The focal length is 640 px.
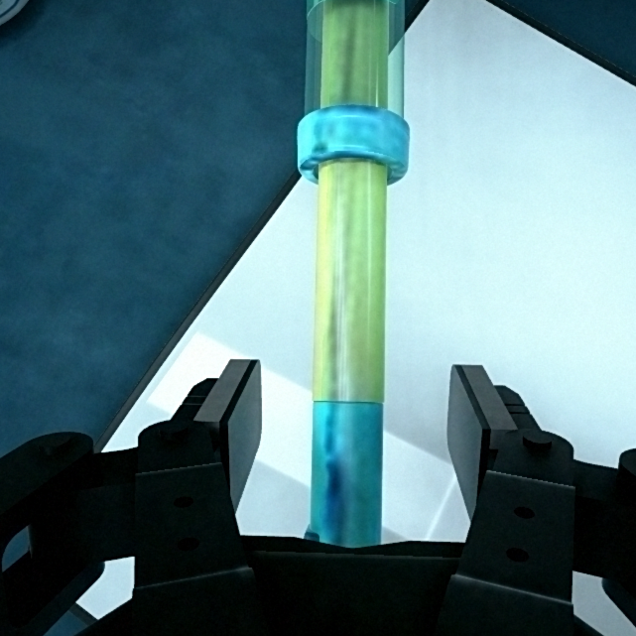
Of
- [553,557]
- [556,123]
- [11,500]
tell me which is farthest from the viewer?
[556,123]

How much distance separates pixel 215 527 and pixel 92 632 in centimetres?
1.7

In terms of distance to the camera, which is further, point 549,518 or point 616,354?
point 616,354

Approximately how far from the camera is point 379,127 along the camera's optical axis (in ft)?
0.499

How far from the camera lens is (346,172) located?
6.12 inches

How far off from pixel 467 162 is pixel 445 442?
113 mm

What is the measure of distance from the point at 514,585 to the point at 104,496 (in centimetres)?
6.8

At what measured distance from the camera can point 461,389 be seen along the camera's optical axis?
0.455 ft

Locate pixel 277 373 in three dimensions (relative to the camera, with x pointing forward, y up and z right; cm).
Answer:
(25.3, -2.2, -1.6)

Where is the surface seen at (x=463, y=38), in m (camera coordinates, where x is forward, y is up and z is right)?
(0.268, 0.119, 0.062)

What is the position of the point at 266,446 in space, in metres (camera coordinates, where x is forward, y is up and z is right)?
(0.249, -0.050, -0.020)

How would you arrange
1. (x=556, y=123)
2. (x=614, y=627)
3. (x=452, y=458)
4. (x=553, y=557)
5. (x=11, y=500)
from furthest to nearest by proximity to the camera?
(x=556, y=123), (x=614, y=627), (x=452, y=458), (x=11, y=500), (x=553, y=557)

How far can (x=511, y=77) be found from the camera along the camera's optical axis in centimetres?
26.5

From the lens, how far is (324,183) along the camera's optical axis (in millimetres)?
159

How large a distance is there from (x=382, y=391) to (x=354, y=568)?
0.243 ft

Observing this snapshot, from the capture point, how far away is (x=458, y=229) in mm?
257

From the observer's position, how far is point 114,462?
0.373 ft

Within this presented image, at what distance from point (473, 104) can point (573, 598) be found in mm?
196

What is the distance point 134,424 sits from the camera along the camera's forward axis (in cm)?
25.4

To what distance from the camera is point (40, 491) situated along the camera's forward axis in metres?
0.097

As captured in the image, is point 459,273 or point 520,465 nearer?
point 520,465

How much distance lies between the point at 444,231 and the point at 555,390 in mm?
76

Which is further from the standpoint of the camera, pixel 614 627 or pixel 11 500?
pixel 614 627
